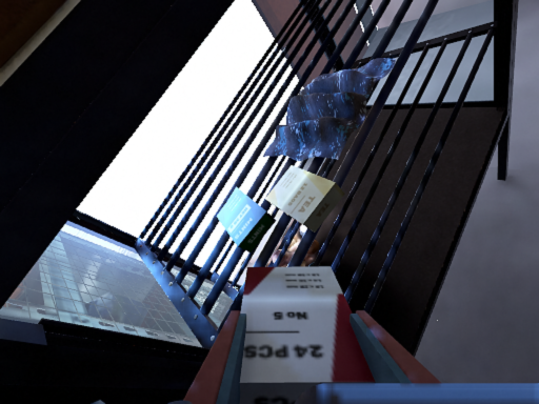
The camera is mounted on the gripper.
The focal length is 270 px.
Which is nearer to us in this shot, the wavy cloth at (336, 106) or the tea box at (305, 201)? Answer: The tea box
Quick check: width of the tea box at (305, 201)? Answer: 57 mm
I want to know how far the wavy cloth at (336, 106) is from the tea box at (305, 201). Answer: 147 mm
